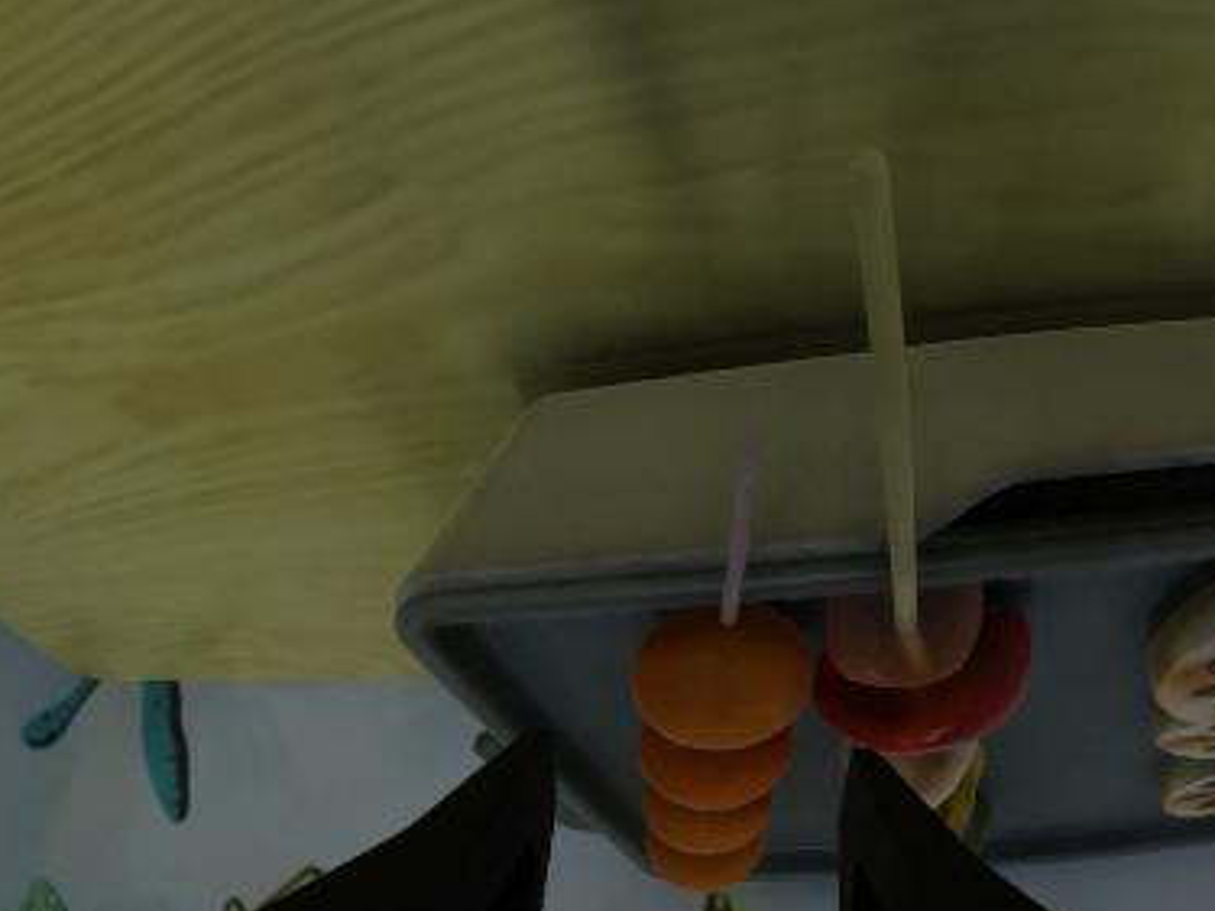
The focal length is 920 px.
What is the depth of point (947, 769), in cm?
17.6
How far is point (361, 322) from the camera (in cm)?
20.3
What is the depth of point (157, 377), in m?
0.220
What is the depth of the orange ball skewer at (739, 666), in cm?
15.6
